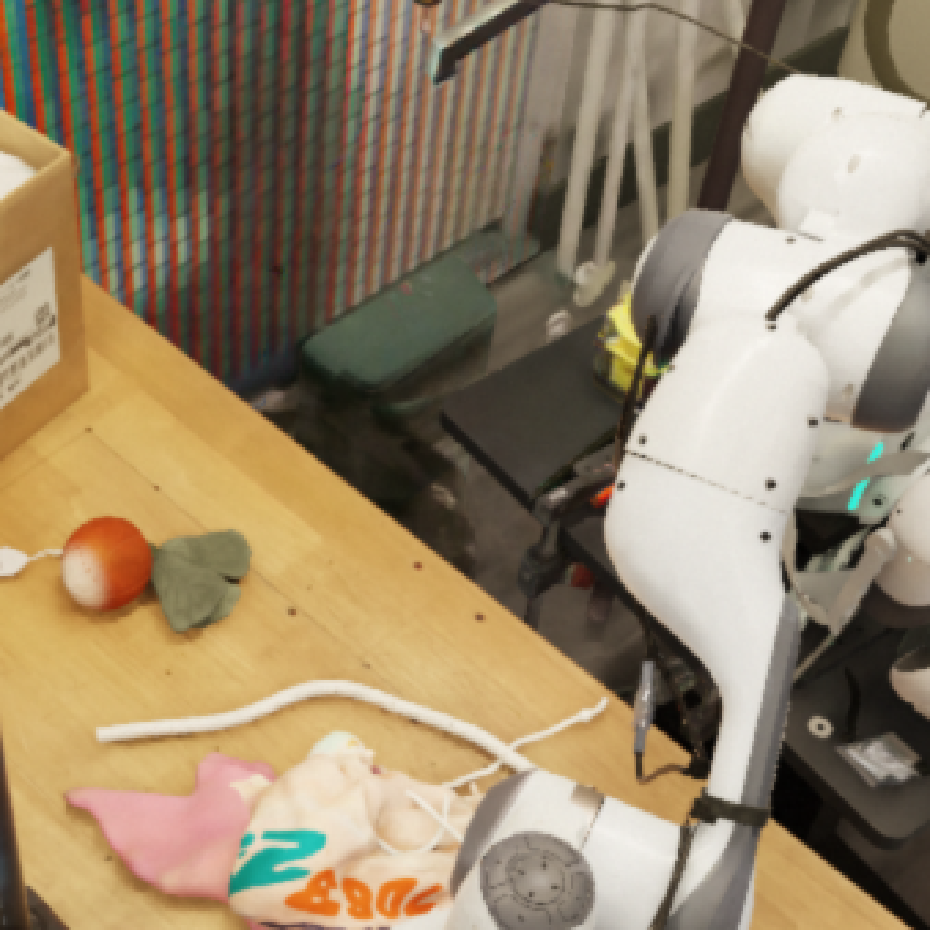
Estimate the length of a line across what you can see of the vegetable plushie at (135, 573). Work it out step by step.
Physical size ≈ 17.0 cm
Edges: (60, 565), (238, 585)
Size in the image = √((238 − 60)² + (585 − 565)²) = 179 px
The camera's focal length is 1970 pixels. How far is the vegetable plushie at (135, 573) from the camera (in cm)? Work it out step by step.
Distance from the camera = focal length × physical size / size in the image = 1970 × 17.0 / 179 = 187.1 cm
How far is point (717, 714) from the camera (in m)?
1.763
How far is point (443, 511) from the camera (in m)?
2.919
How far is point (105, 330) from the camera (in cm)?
206.2
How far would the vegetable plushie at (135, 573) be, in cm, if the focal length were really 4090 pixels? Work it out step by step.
Distance from the camera = focal length × physical size / size in the image = 4090 × 17.0 / 179 = 388.4 cm
